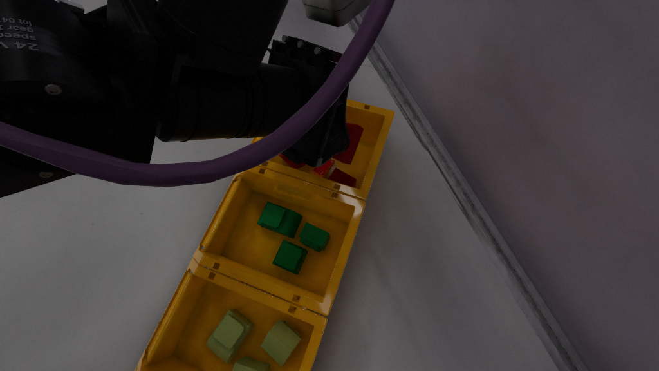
how far the point at column 62, row 232 from the light green toy brick at column 226, row 341
A. 160 mm
B. 87 mm
C. 293 mm
=> C. 293 mm
Which has the lower depth value, the point at column 60, row 243 or the light green toy brick at column 226, row 341?
A. the light green toy brick at column 226, row 341
B. the point at column 60, row 243
=> A. the light green toy brick at column 226, row 341
How far away from the viewer does the point at column 460, row 232 sit?
A. 358 mm
B. 1368 mm
C. 700 mm
D. 2672 mm
=> A. 358 mm
Which object, the point at column 354, row 218 or the point at column 258, row 34, has more distance to the camera?
A. the point at column 354, row 218
B. the point at column 258, row 34
=> A. the point at column 354, row 218
Tell me the distance from the viewpoint to the point at column 107, row 89.
A. 30 mm
B. 125 mm
C. 61 mm
D. 15 mm
=> B. 125 mm
How far away from the viewer does the point at column 29, row 109 sit?
A. 51 mm
B. 103 mm
C. 207 mm
=> B. 103 mm
